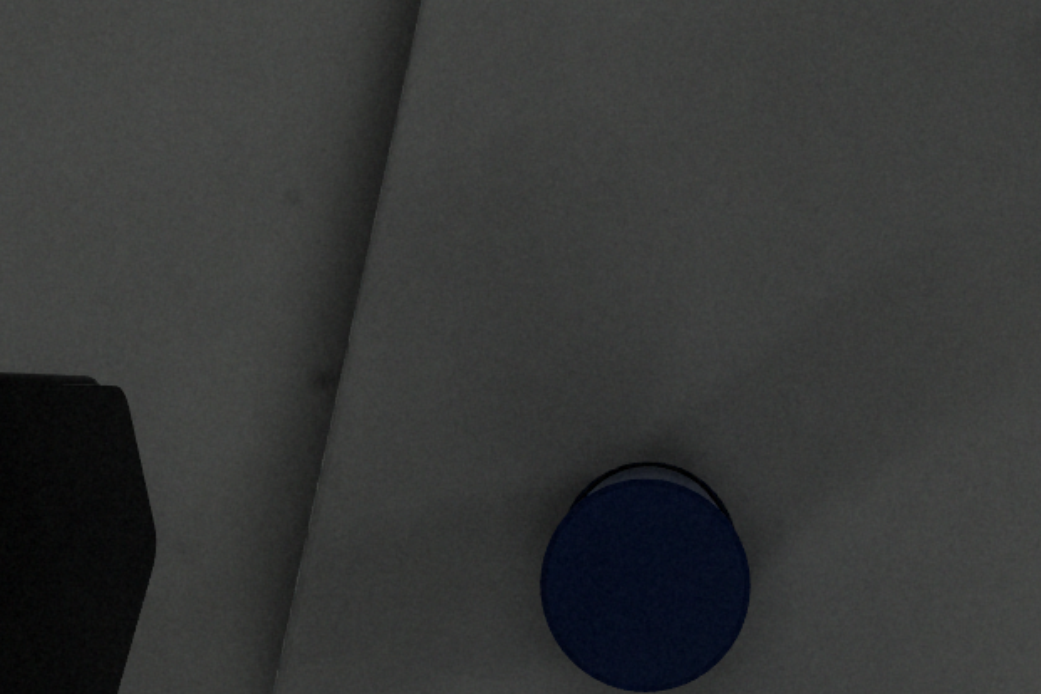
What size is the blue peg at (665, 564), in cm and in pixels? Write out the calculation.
True size ~ 1.6 cm
Edges: (570, 660), (720, 509)
Size in the image = sqrt((720 - 570)**2 + (660 - 509)**2) = 213 px
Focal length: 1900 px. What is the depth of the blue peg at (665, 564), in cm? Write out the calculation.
Depth = focal length * true size / size in the image = 1900 * 1.6 / 213 = 14.3 cm
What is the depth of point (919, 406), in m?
0.18
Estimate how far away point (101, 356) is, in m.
0.20
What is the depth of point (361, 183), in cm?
19.8
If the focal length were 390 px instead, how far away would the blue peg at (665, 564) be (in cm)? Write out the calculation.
Depth = focal length * true size / size in the image = 390 * 1.6 / 213 = 2.9 cm
